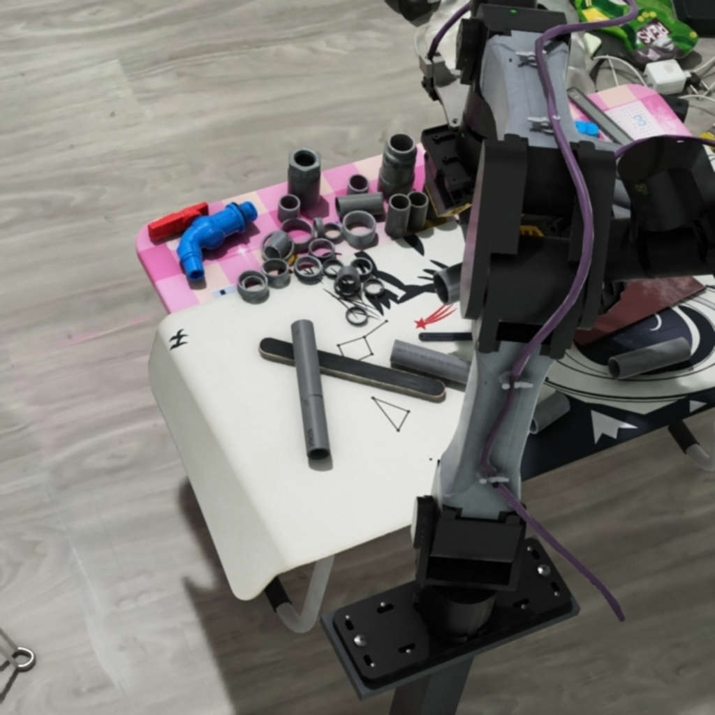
The grey short pipe at (539, 422): more than 9 feet from the lens or not?
no
In terms of distance from the camera, does point (510, 276) exceed the blue tap at (234, 220)?
no
Range to the white charger at (662, 76) (feet)?
7.6
Tell me how far into the scene point (100, 313) sits, measured from the camera. Give it in feet.
6.6
Determine whether point (472, 280) is positioned farther from the camera than point (580, 489).
no
